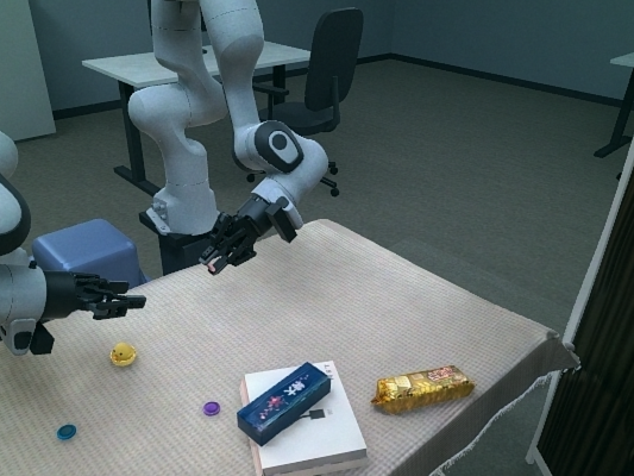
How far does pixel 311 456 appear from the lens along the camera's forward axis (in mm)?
814

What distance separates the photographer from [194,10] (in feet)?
3.87

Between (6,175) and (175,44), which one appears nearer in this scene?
(6,175)

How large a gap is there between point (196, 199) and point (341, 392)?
27.68 inches

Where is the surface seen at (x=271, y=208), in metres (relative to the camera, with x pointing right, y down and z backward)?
(-0.088, -0.057, -1.037)

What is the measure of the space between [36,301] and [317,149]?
23.91 inches

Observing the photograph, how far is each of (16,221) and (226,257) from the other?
1.493 feet

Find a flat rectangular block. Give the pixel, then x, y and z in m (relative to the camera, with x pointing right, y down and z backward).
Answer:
(327, 430), at (0.017, 0.310, -0.858)

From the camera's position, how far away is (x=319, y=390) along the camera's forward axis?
89.6 cm

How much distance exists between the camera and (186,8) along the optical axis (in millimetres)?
1161

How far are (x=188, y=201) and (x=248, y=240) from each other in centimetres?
38.4

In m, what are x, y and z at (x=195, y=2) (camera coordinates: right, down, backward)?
(-0.266, -0.514, -1.164)

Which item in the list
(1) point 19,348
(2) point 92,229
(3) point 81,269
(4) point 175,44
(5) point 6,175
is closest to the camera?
(1) point 19,348

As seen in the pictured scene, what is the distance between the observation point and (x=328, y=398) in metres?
0.92

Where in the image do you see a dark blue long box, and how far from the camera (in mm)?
(282, 407), 853 mm

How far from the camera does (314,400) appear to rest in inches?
35.28

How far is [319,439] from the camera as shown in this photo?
84.1cm

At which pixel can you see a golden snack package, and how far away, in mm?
(400, 396), 930 mm

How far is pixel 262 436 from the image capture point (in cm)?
81.3

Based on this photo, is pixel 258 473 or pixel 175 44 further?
pixel 175 44
